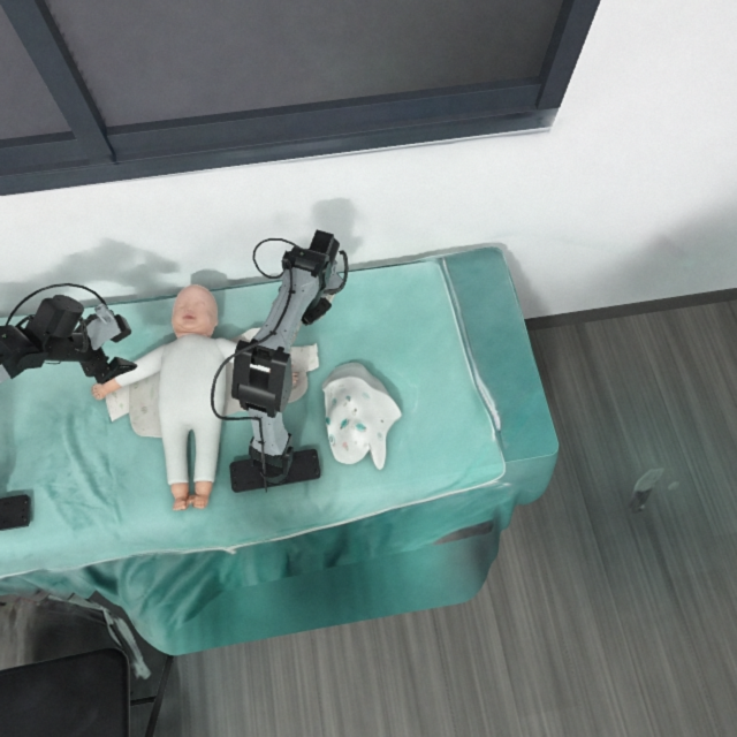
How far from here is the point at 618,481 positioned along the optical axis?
2168 mm

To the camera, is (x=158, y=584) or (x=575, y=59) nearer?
(x=575, y=59)

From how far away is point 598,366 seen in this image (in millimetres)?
2329

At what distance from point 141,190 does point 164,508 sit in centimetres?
69.2

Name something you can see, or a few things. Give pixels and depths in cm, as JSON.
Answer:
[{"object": "baby doll", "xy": [192, 323], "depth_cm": 150.1}, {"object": "white baby clothes", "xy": [350, 427], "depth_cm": 145.5}]

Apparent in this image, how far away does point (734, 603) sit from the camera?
6.642ft

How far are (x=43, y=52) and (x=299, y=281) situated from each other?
541 millimetres

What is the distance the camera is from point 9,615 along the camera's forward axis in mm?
1979

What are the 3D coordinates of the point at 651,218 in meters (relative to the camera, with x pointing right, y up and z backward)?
(0.795, 0.423, -1.815)

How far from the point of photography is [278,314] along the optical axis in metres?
1.11

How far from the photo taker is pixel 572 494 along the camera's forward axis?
214.9 cm

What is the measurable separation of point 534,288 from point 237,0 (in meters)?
1.34

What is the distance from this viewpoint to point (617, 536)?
209.9 centimetres

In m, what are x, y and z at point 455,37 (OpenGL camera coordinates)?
(0.159, 0.606, -1.181)

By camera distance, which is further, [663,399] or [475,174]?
[663,399]

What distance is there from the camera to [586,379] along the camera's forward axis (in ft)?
7.58

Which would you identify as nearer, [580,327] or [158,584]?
[158,584]

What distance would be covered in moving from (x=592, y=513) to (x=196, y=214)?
154.8cm
